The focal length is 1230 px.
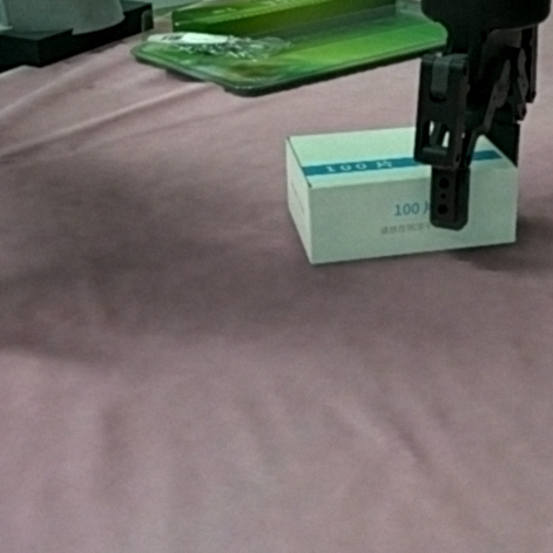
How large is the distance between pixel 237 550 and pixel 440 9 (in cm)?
34.6

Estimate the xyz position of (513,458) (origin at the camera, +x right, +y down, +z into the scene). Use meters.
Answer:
(0.104, 0.080, 0.530)

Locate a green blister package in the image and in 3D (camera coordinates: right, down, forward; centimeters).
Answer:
(285, 22), at (1.0, -23.9, 118.4)

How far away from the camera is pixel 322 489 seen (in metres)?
0.515

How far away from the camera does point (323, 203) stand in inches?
28.11

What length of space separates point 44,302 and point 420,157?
22.3 cm

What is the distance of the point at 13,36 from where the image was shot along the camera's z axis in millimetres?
1148

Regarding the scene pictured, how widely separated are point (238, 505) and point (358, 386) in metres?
0.110

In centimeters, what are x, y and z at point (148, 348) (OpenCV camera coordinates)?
(-6.5, 3.7, 64.0)

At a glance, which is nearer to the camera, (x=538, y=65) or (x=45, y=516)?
(x=45, y=516)

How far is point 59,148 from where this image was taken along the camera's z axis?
3.060 feet

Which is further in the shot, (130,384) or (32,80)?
(32,80)

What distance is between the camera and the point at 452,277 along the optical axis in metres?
0.705

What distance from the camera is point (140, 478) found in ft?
1.737

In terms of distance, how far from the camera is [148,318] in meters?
0.671

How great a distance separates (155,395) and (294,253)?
0.590 feet

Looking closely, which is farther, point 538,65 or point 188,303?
point 538,65

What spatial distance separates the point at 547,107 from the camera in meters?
1.001
